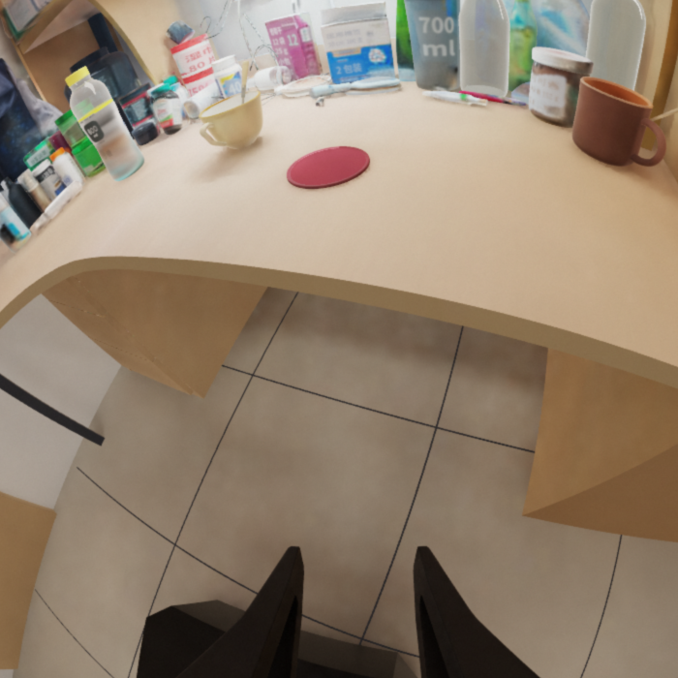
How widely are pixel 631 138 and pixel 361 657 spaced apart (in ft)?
3.22

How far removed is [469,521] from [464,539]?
0.153 ft

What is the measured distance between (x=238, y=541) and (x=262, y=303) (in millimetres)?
828

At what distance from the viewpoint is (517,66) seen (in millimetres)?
414

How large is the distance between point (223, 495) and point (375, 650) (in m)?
0.59

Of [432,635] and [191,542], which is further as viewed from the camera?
[191,542]

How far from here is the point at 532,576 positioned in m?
0.64

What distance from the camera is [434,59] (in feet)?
1.42

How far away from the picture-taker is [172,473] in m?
0.99

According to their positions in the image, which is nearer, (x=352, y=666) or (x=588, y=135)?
(x=588, y=135)

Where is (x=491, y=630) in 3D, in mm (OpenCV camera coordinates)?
(359, 693, 588)

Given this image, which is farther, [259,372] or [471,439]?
[259,372]

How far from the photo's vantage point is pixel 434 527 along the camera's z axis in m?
0.77

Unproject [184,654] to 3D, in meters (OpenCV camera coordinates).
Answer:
(-0.341, 0.648, 0.483)

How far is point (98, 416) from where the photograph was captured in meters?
1.18

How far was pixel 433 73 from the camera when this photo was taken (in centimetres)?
45.5

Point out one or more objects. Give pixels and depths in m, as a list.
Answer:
- clear water bottle [92,118]: 0.415 m
- glass bottle [491,55]: 0.377 m
- pill bottle [164,104]: 0.553 m
- cream mug [234,124]: 0.405 m
- large brown mug [611,122]: 0.260 m

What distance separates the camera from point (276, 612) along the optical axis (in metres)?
0.06
